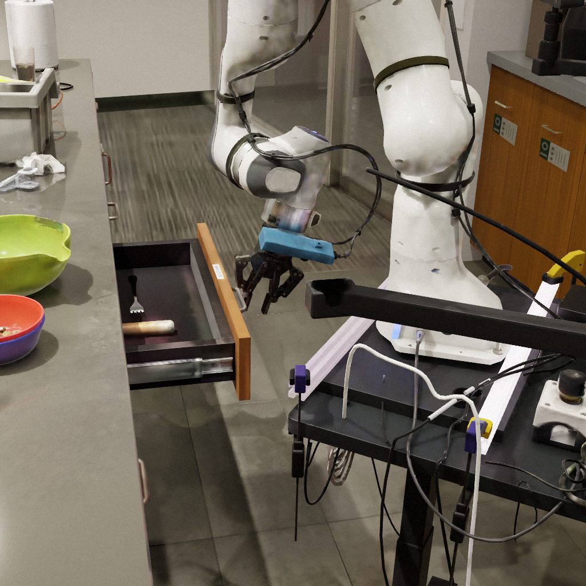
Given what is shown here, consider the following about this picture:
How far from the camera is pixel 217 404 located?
2.79 m

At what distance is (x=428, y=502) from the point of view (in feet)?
3.74

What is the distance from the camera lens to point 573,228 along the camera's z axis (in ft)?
9.90

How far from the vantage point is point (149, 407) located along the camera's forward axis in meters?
2.77

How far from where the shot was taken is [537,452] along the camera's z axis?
1190 millimetres

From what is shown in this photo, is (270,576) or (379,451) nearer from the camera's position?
(379,451)

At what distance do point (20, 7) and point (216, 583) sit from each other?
1.89 m

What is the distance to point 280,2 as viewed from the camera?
1.32 metres

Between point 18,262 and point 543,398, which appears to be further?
point 18,262

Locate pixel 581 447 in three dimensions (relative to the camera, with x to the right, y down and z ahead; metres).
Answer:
(0.389, 0.208, 1.184)

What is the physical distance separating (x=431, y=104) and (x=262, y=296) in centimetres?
236.6

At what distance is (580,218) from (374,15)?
6.459 ft

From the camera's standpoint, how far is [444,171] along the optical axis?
1.32 m

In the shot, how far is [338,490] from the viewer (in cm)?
242.1

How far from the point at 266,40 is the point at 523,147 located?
2188 millimetres

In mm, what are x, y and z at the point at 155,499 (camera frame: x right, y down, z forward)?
(-369, 556, 2365)

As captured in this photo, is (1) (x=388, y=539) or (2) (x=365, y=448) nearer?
(2) (x=365, y=448)

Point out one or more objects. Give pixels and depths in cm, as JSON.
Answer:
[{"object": "crumpled white paper", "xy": [48, 161], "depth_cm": 196.0}, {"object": "blue bowl", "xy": [28, 342], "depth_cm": 119.1}]
